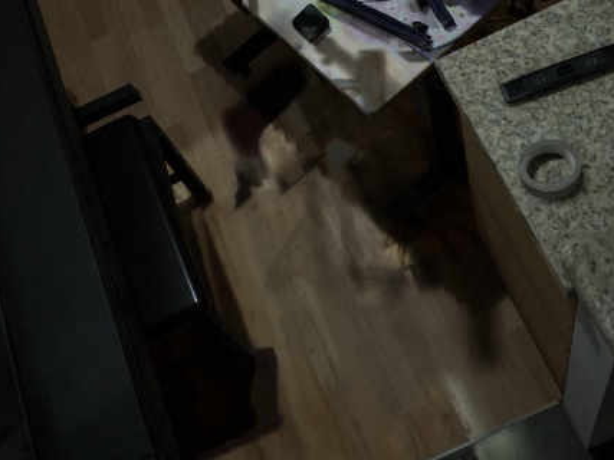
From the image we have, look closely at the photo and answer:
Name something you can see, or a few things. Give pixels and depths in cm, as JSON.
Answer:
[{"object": "tape roll", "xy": [539, 145], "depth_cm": 146.9}, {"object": "small black cube", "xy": [312, 26], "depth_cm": 181.8}, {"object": "black spirit level", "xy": [529, 84], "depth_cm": 153.6}]

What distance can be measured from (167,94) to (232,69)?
26.8 centimetres

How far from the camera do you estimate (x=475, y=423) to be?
2.181 meters

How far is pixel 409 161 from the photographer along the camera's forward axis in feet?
8.243

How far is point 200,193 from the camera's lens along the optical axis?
2583mm

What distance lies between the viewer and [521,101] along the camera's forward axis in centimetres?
154.5

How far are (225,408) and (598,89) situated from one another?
1304 mm

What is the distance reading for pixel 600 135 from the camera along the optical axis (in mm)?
1485

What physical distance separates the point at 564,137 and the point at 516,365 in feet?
2.872

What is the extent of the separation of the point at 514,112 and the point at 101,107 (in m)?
1.596

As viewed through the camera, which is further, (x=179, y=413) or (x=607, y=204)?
(x=179, y=413)

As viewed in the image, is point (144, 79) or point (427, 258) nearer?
point (427, 258)

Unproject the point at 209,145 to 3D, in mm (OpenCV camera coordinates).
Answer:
(-296, -254, 2687)

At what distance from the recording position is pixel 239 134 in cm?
268.0

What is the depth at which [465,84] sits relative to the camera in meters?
1.584

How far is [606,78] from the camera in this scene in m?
1.525

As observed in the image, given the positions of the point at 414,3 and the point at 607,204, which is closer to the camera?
the point at 607,204

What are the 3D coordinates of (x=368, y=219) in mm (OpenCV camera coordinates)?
(172, -30, 2469)
